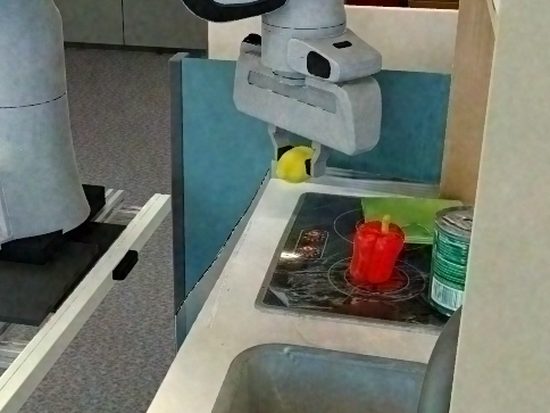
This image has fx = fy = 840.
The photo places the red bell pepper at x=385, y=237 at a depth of 78.0 centimetres.
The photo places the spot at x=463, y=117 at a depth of 94.4 centimetres.
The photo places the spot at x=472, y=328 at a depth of 36.2 centimetres.
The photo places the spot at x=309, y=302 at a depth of 76.7 centimetres.
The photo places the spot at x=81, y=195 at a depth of 90.1 centimetres.
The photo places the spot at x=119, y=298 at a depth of 202.8 centimetres.
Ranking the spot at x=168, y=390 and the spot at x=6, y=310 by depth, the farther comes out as the spot at x=6, y=310.
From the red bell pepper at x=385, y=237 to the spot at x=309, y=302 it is 9.2 centimetres.
